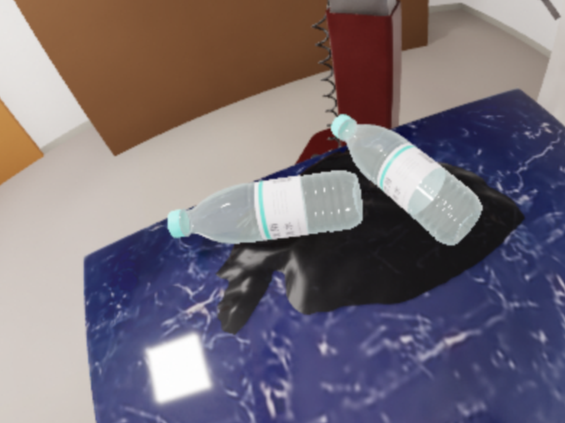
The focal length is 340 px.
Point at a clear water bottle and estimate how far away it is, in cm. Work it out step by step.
Position in the image: (229, 224)
Opposite edges: (179, 223), (361, 197)
Apparent size = sqrt((361 - 179)**2 + (223 - 197)**2) = 184 px
Actual size ~ 19.5 cm
Depth = focal length * actual size / apparent size = 340 * 19.5 / 184 = 36.0 cm
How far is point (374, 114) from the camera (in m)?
0.71
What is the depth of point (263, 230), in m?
0.34
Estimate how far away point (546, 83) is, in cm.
86.8
